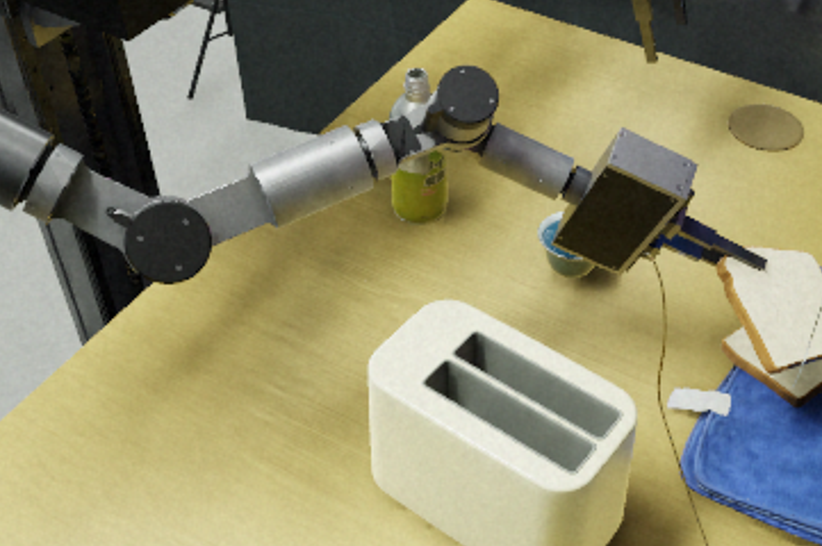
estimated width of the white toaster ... 25.8 centimeters
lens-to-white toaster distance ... 86.8 centimeters
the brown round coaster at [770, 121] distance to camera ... 147.1 centimeters
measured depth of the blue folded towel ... 103.3 centimeters
